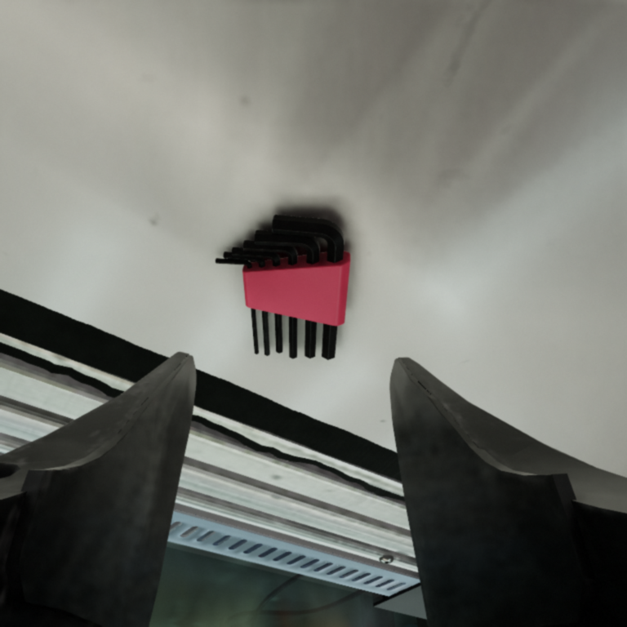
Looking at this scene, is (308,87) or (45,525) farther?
(308,87)

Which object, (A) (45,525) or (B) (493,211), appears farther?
(B) (493,211)

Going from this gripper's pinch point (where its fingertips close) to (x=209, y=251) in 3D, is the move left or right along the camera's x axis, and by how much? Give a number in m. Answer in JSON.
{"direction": "left", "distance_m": 0.029}

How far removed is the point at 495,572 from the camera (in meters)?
0.077

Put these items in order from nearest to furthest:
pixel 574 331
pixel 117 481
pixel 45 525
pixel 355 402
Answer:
pixel 45 525 < pixel 117 481 < pixel 574 331 < pixel 355 402

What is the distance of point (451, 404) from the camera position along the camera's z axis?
107 mm

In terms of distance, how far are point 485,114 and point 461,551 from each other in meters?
0.108

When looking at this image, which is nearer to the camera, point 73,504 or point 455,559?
point 73,504

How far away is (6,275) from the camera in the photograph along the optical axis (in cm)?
17.1

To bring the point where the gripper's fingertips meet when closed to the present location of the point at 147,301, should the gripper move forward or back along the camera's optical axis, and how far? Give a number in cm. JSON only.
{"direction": "forward", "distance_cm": 3.8}

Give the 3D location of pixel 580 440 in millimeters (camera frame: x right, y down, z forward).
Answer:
(128, 61, 245)

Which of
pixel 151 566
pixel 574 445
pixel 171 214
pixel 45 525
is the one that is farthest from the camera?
pixel 574 445

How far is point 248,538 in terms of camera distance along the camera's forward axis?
303mm

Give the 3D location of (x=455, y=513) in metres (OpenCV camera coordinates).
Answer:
(0.027, 0.038, 0.095)

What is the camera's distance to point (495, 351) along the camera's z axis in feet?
0.658

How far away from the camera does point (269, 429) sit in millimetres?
230

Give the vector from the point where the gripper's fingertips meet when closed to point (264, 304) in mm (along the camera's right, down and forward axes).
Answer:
(-13, -11, 32)

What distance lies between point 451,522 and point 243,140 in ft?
0.354

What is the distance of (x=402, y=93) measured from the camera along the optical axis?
132 millimetres

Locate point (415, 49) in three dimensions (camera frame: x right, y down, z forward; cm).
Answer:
(2.5, -6.5, 12.5)

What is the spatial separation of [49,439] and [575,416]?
0.221 metres

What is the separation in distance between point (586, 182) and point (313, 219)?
3.22 inches

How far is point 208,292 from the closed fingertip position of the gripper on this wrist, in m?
0.050

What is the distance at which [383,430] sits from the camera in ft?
0.775

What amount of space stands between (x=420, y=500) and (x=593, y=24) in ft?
0.396

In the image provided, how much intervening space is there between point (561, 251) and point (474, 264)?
0.028 meters

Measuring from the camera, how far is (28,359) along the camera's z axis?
0.194m
